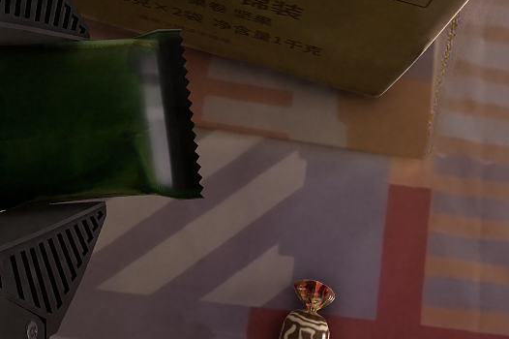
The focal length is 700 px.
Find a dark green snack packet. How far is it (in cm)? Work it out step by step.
Position in the image: (104, 106)
Edge pixels: (92, 39), (102, 198)
Apparent span = √((102 − 92)² + (198 − 39)²) = 159 px
Real span ≈ 4.4 cm
Distance = focal length × real span ÷ apparent span = 700 × 4.4 ÷ 159 = 19.4 cm
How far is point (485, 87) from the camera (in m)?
0.41
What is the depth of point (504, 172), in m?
0.41
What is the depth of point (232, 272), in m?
0.37
